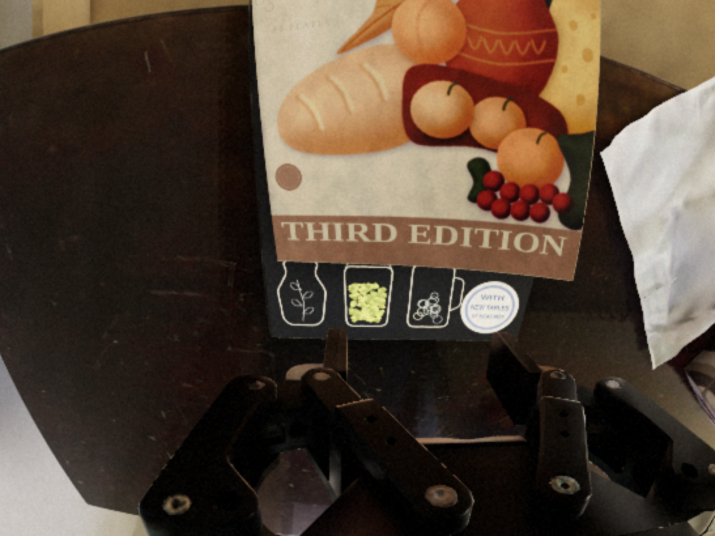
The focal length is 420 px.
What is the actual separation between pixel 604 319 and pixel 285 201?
0.240 m

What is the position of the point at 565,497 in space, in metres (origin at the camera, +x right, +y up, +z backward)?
(0.039, -0.042, -0.063)

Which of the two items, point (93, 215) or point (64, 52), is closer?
point (64, 52)

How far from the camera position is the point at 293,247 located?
0.603ft

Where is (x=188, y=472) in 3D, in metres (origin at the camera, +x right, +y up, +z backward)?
(-0.035, -0.041, -0.073)

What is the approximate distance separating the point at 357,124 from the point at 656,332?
279 mm

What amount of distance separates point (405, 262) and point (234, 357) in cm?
15.7

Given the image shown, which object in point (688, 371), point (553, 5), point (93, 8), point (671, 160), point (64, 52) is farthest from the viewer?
point (688, 371)

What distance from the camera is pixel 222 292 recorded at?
9.93 inches

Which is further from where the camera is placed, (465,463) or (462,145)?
(462,145)

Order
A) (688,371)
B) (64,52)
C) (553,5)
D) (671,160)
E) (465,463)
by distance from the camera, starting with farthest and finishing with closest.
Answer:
(688,371)
(671,160)
(64,52)
(553,5)
(465,463)

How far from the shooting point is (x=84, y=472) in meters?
0.350

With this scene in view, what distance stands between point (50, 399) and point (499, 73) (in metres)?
0.412

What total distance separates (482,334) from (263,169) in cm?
15.1

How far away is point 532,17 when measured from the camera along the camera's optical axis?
0.416 ft

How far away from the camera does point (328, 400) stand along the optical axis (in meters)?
0.103

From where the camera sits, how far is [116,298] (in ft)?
0.826

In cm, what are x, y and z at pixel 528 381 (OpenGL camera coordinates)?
(5.6, -3.6, -12.6)

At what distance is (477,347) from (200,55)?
24.8cm

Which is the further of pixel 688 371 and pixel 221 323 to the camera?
pixel 688 371

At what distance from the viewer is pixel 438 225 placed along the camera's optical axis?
16.9cm

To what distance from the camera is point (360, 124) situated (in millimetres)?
155

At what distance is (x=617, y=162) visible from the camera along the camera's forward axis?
206 mm
